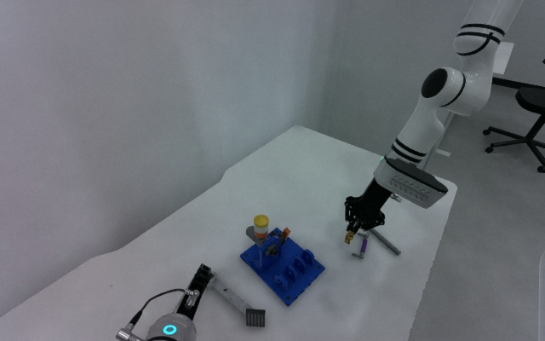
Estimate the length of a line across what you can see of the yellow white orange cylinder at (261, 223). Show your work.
True size ≈ 4.7 cm
Edges: (261, 214), (261, 237)
Size in pixels = 237 - 214 = 23 px
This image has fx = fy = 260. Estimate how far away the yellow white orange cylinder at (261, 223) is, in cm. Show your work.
Distance from the camera = focal length × true size / size in pixels = 260 × 4.7 / 23 = 53.1 cm
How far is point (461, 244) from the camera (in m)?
1.517
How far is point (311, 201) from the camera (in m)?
0.725
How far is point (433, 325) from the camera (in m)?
1.167
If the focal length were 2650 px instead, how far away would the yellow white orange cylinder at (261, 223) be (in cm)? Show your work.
Distance from the camera = focal length × true size / size in pixels = 2650 × 4.7 / 23 = 541.5 cm
